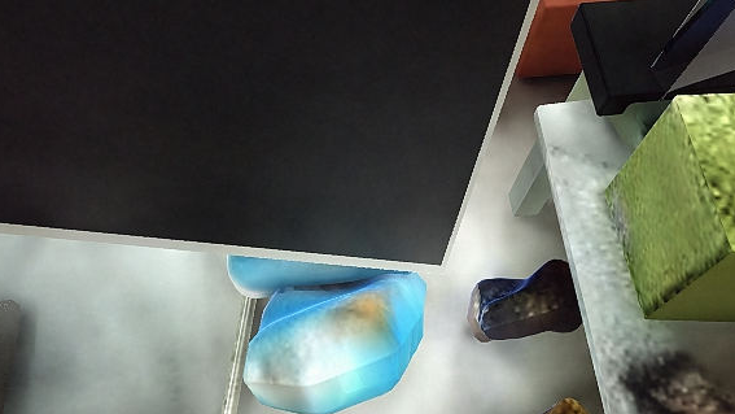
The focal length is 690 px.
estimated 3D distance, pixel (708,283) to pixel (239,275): 22 cm
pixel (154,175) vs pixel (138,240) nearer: pixel (154,175)
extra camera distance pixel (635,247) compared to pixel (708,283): 4 cm
